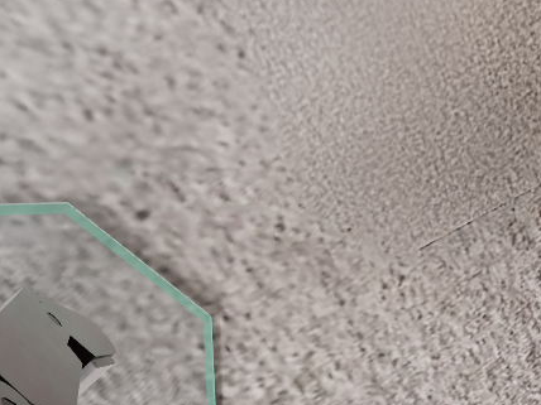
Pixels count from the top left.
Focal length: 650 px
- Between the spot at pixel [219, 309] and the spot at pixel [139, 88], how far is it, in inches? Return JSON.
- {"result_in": 3.6}
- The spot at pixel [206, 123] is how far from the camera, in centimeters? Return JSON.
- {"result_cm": 24.5}
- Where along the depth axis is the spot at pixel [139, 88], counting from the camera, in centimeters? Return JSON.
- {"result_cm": 23.5}
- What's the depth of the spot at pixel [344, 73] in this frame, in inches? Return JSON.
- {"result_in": 10.2}
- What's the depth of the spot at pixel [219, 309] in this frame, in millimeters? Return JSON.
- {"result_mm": 260}
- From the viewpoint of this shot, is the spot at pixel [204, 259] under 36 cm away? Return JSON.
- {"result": true}
